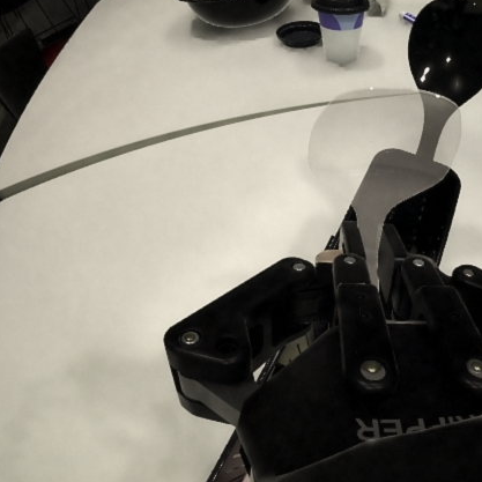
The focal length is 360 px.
State the lateral offset of the black spoon @ column 455, row 60 with respect to the gripper tips.
=> right 7.0 centimeters
Along the direction of approach, how far does the black spoon @ column 455, row 60 lie ahead of the tips?
=> about 8.7 centimeters
How far is the paper coffee cup @ column 340, row 31 from my fingertips?
=> about 39.8 centimeters
